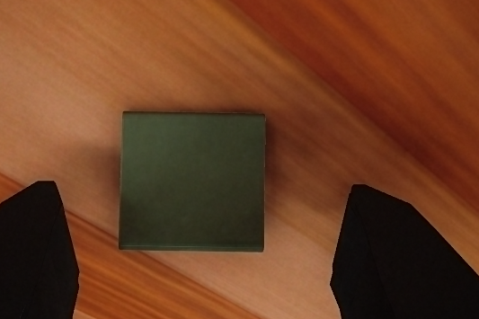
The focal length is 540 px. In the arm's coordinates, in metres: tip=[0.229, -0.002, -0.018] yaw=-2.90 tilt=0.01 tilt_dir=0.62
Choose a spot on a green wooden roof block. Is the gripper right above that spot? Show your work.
Green wooden roof block: at (191, 164)
Spot straight below the gripper: (205, 174)
Offset right in the picture ≈ -0.003 m
Offset up in the picture ≈ 0.009 m
Picture right, in the arm's axes = (cos(yaw), sin(yaw)) = (cos(-2.90), sin(-2.90)) = (-0.971, -0.239)
Picture up, in the arm's axes = (-sin(yaw), cos(yaw)) = (0.239, -0.971)
Move = offset right × picture right + offset up × picture up = -0.003 × (-0.971, -0.239) + 0.009 × (0.239, -0.971) = (0.005, -0.008) m
Goal = tip + move = (0.229, -0.002) + (0.005, -0.008) = (0.234, -0.010) m
Distance to move = √(0.005² + (-0.008)²) = 0.009 m
Lined up (within 0.02 m)? 0.009 < 0.02, so yes
